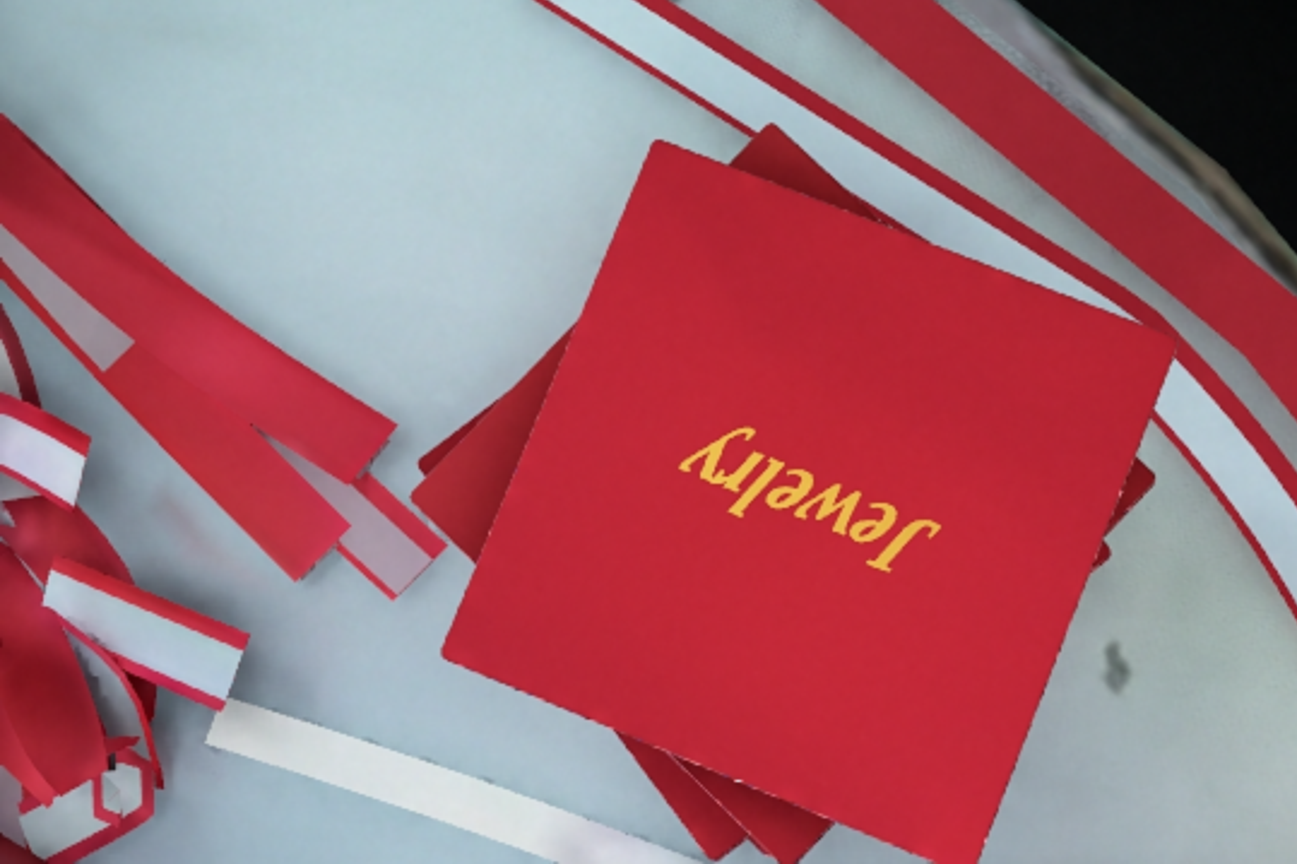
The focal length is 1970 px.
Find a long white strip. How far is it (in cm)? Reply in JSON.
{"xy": [345, 754], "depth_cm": 39.2}
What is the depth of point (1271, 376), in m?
0.390
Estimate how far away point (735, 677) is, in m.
0.304
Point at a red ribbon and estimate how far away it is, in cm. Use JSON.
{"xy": [1016, 111], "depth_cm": 39.8}
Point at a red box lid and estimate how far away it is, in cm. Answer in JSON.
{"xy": [889, 472], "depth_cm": 30.6}
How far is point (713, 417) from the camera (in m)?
0.309
